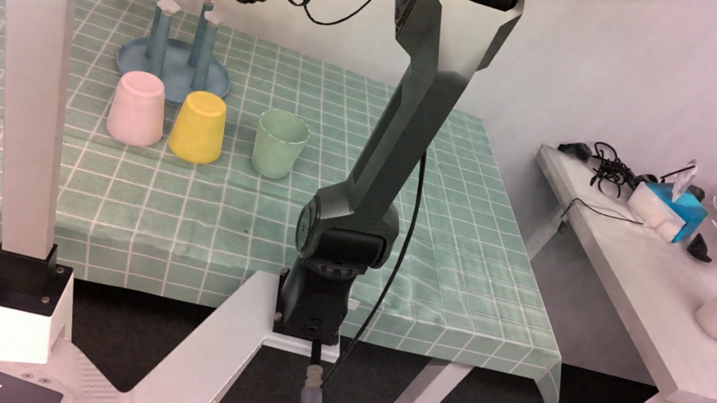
The point at (262, 7) is at a depth of 1.123 m.
The camera sees the green cup at pixel (283, 126) at a depth of 0.880 m.
Looking at the yellow cup at pixel (199, 137) and the point at (281, 95), what sits nearer the lens is the yellow cup at pixel (199, 137).
Of the two, the pink cup at pixel (141, 87) and the point at (7, 401), the farther is the pink cup at pixel (141, 87).
The camera is separated from the point at (620, 234) by 1.178 m.
As for the point at (26, 381) and the point at (479, 332), the farther away is the point at (479, 332).
The camera depth at the point at (467, 260) is 0.917 m.
